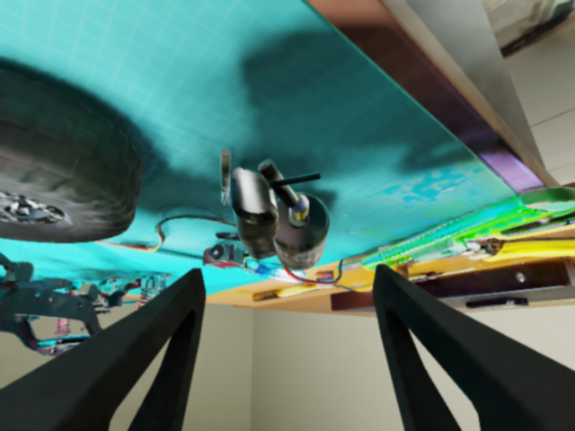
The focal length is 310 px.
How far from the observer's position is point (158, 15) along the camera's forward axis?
7.1cm

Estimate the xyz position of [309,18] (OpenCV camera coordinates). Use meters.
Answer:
(0.005, -0.046, 0.072)

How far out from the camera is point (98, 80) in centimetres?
8.8

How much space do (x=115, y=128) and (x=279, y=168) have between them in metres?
0.06

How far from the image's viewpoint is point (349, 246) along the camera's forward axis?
0.24 m

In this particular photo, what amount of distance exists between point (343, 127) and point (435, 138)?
3.6 cm

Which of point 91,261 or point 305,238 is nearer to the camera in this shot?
point 305,238

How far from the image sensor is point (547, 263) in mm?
331

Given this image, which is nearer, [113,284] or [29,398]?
[29,398]

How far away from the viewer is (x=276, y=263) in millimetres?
287

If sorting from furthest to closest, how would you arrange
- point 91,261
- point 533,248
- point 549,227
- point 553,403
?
point 91,261 > point 533,248 > point 549,227 > point 553,403

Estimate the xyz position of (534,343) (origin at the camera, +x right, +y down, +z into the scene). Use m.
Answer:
(0.980, 0.509, 1.238)

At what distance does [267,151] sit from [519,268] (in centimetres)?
36.1

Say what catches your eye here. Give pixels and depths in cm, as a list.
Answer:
- grey electric motor [295,238]: 14.0 cm
- servo [223,258]: 22.1 cm
- large green utility knife [525,206]: 15.9 cm
- model car chassis [71,299]: 22.1 cm

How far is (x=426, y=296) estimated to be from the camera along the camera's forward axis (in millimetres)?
85

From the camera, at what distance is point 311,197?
0.485ft

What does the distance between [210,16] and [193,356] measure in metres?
0.10

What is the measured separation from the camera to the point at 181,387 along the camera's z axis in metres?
0.09
